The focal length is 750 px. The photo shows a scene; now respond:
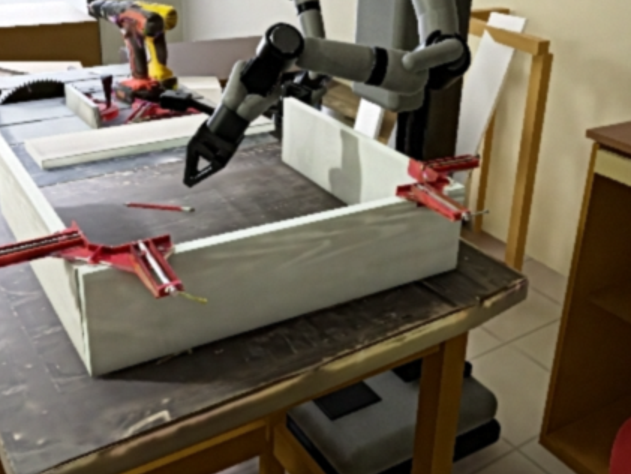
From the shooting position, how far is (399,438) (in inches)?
71.00

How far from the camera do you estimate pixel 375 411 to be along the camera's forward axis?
6.144 ft

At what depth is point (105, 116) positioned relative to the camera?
1.650 m

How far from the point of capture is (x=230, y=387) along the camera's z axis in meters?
0.854

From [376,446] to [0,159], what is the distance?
1071 mm

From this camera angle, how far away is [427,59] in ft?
3.919

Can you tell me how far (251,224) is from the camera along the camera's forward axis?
47.78 inches

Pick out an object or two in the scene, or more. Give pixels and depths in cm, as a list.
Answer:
- red corner clamp [146, 258]: 82.8 cm
- white wooden board [18, 186]: 102.4 cm

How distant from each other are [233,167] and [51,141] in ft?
1.194

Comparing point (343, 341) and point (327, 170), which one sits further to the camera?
point (327, 170)

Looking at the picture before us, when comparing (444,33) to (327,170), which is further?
(327,170)

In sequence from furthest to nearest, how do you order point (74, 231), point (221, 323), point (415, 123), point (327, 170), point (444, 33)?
point (415, 123)
point (327, 170)
point (444, 33)
point (221, 323)
point (74, 231)

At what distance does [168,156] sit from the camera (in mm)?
1479

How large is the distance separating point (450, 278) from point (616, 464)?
108.6 cm

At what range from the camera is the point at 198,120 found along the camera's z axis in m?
1.621

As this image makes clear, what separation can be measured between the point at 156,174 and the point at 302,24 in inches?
27.30

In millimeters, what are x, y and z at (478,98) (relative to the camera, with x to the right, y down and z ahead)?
(550, -465, 2490)

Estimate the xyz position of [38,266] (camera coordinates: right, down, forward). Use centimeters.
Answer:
(-36.8, 3.8, 102.3)
